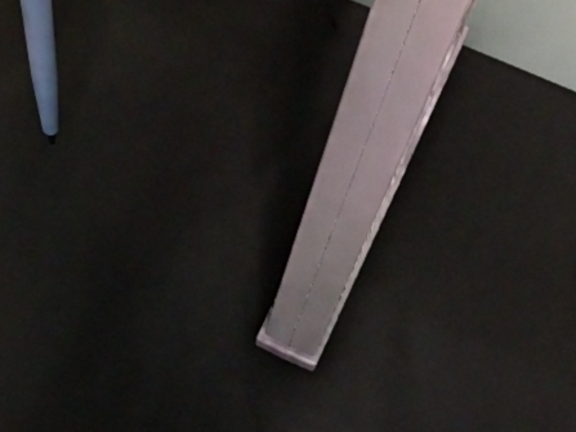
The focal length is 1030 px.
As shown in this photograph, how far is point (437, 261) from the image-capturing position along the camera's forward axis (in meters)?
0.425

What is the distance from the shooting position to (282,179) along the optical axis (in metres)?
0.432

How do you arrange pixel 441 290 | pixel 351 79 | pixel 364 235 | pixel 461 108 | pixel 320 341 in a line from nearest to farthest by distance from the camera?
1. pixel 351 79
2. pixel 364 235
3. pixel 320 341
4. pixel 441 290
5. pixel 461 108

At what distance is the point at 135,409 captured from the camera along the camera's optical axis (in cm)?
39.3

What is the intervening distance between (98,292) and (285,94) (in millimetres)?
118

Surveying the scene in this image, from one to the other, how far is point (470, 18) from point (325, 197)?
0.170m

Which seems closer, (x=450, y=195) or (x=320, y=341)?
(x=320, y=341)

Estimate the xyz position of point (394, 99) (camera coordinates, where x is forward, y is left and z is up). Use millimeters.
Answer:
(269, -28, 30)

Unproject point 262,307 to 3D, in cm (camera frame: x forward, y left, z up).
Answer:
(41.2, 1.0, -3.7)

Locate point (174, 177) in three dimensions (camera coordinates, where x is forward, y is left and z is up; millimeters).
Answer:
(429, 47, 16)

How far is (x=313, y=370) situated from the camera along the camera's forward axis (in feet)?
1.326

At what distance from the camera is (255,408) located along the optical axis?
397 mm

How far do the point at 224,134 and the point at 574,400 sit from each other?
0.178 meters

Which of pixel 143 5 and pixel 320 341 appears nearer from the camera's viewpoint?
pixel 320 341

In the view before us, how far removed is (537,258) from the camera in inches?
16.87

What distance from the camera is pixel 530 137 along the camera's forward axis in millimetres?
448

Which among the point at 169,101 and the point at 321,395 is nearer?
the point at 321,395

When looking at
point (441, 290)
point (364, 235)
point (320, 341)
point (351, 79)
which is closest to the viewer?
point (351, 79)

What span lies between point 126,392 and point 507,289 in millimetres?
159

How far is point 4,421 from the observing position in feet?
1.270

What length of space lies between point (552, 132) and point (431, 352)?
0.373 feet

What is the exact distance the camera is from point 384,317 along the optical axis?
16.31 inches

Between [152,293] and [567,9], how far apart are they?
199 mm
